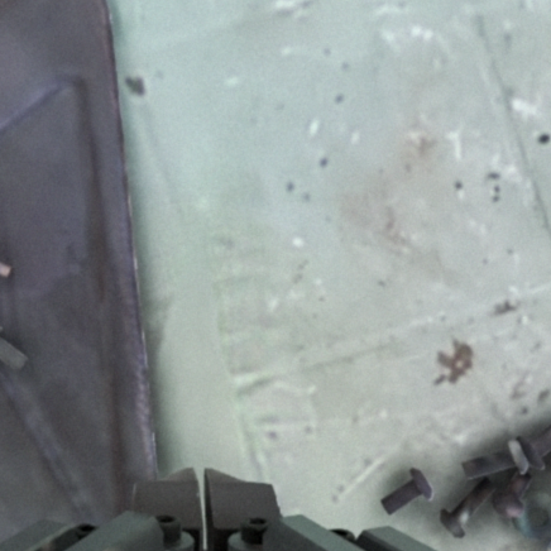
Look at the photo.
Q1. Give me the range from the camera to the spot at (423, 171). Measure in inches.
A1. 10.9 in

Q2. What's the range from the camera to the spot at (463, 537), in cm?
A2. 27.4 cm

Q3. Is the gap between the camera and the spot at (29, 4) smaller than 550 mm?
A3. Yes

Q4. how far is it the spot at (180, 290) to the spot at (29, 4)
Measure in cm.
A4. 9.1 cm

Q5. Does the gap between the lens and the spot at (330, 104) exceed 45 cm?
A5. No

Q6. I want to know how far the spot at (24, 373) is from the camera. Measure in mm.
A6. 268 mm

